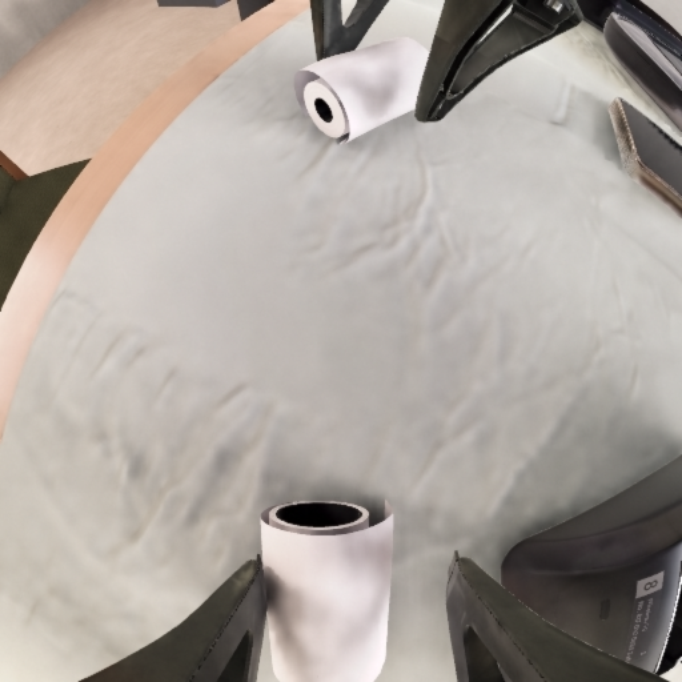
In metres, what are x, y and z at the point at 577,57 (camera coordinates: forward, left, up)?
(0.165, -0.202, 0.242)

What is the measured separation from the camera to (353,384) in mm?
107

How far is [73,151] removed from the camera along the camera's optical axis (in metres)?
0.748

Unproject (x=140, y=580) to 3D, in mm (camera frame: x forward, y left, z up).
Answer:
(88, 74, -89)

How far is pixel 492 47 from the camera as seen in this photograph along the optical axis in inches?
3.09

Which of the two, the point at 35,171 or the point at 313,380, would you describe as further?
the point at 35,171

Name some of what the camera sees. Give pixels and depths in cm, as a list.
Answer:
- smartphone (654, 145): 12.8 cm
- white paper roll (303, 544): 6.8 cm

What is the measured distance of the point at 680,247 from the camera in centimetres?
12.7

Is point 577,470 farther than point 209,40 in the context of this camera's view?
No

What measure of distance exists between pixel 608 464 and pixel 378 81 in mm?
179

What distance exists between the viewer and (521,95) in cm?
14.4

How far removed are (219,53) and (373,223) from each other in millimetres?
164

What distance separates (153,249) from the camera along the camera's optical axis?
0.381ft

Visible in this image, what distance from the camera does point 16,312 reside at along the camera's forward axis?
0.367 feet

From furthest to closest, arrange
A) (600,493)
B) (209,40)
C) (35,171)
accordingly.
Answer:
(209,40) > (35,171) > (600,493)

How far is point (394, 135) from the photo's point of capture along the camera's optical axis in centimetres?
12.9

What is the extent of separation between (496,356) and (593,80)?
0.864 feet
